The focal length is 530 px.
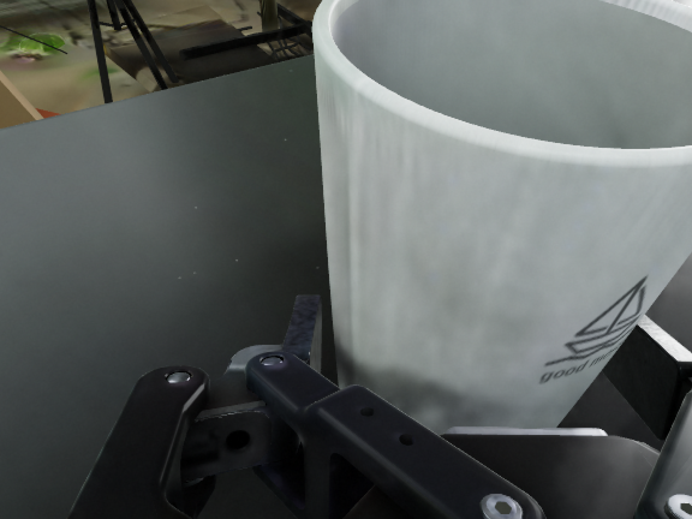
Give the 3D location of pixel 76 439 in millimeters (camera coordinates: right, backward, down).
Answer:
(-85, -170, 57)

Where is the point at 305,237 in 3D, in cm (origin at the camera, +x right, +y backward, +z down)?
(-1.8, -24.1, -1.0)

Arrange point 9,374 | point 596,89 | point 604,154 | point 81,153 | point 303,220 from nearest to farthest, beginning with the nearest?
point 604,154, point 596,89, point 9,374, point 303,220, point 81,153

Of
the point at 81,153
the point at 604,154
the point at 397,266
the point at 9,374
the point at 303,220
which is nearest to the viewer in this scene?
the point at 604,154

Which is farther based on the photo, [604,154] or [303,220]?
[303,220]

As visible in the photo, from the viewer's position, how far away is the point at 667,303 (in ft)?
0.71

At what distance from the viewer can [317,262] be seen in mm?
229

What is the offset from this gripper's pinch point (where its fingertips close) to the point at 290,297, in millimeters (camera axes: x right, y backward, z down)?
(-58, -45, -1)

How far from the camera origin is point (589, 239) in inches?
3.00

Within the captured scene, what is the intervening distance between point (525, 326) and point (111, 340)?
159 millimetres

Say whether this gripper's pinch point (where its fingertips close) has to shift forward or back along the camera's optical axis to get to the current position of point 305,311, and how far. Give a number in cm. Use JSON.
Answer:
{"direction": "back", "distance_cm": 2.7}

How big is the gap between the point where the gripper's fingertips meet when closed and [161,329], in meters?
0.11

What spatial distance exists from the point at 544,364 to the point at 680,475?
0.099 ft

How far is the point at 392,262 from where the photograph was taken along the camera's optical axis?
0.09m

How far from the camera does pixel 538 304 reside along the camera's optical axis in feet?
0.29

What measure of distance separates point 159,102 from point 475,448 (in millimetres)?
302

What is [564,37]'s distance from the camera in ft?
0.42

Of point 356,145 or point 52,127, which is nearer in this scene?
point 356,145

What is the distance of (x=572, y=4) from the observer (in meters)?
0.12

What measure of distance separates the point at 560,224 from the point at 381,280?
0.04 metres

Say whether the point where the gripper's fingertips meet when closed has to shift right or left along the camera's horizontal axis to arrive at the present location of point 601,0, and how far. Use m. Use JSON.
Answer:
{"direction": "right", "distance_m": 0.024}

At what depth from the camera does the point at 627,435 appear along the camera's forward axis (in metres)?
0.17

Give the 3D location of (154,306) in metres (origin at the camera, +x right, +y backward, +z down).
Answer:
(-0.075, -0.210, 0.019)

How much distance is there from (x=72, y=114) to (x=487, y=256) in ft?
1.00

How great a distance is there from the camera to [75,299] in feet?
0.69

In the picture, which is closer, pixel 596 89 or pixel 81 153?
pixel 596 89
